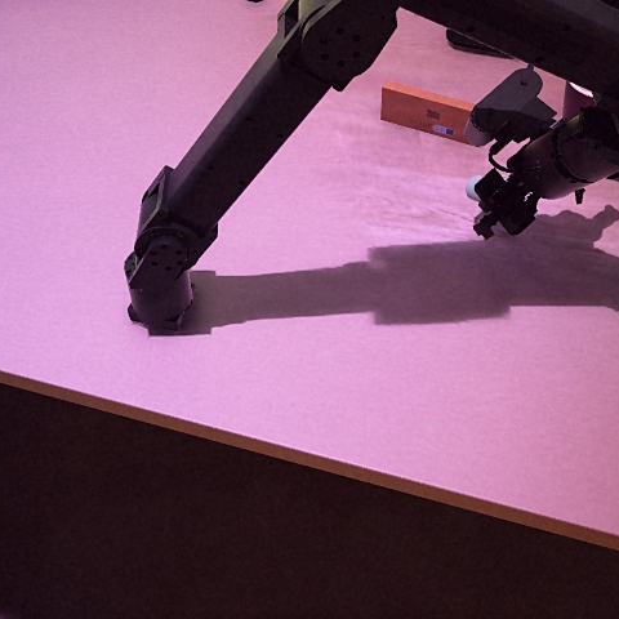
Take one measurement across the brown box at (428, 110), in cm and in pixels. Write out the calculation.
Physical size ≈ 4.9 cm
Edge pixels: (423, 131), (434, 92)
Size in pixels = √((434 − 423)² + (131 − 92)²) = 41 px
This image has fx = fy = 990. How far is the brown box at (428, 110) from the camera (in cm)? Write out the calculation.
Depth = focal length × physical size ÷ size in pixels = 990 × 4.9 ÷ 41 = 118.3 cm
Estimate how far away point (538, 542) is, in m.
1.60
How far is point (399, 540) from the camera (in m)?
1.62
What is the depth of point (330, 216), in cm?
106.8
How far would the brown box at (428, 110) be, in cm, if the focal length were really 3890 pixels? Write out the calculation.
Depth = focal length × physical size ÷ size in pixels = 3890 × 4.9 ÷ 41 = 464.9 cm
